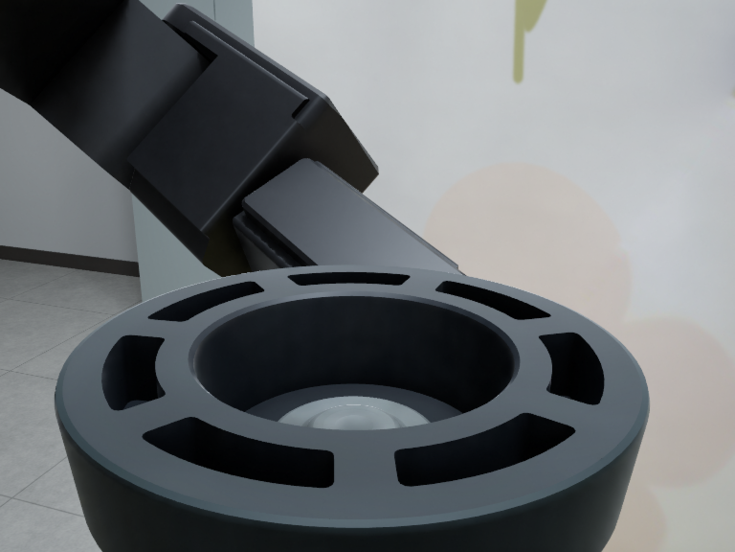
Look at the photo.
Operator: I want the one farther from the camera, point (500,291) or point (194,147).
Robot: point (194,147)
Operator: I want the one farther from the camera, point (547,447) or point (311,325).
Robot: point (311,325)
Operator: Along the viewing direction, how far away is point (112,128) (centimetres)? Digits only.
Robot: 38.8
